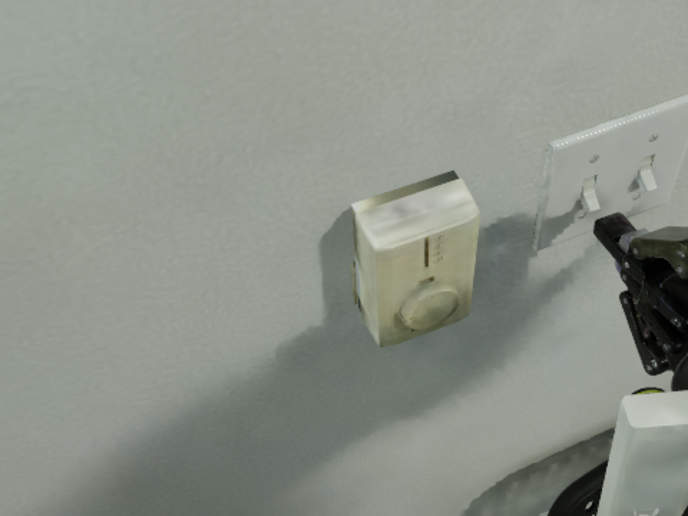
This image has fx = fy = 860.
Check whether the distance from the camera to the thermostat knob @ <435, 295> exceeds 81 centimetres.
no
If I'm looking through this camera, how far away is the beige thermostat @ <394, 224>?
52.0 centimetres
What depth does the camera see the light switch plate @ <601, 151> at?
58.2 centimetres
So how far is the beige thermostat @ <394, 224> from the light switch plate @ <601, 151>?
16.3 centimetres
